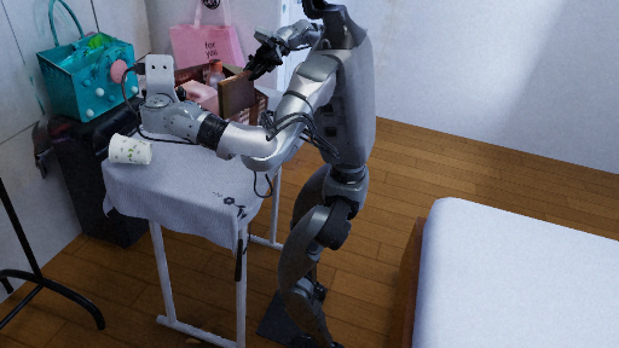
Checking: how far is the white leaf print paper cup at (x=127, y=152) from my camera right now, in m? Number only.
0.89
which of the spot at (x=194, y=168) and the spot at (x=406, y=315) does the camera see from farther away
spot at (x=406, y=315)
how far between the white leaf print paper cup at (x=127, y=152) and the teal handbag at (x=88, y=91)
In m, please. Number only.
0.56
what depth is the spot at (x=39, y=274) at
In m, please. Number only.
1.28
